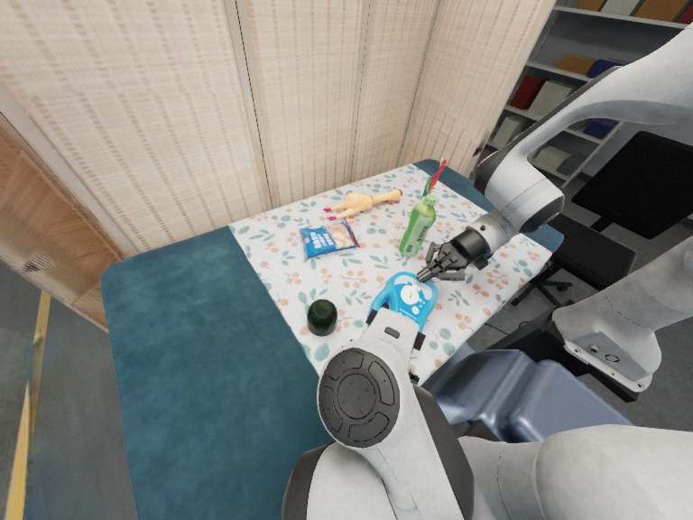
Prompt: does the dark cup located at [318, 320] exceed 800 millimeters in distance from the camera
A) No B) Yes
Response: A

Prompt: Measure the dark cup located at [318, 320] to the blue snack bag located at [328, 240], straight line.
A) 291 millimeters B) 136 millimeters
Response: A

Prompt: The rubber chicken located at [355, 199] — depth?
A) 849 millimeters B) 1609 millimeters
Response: A

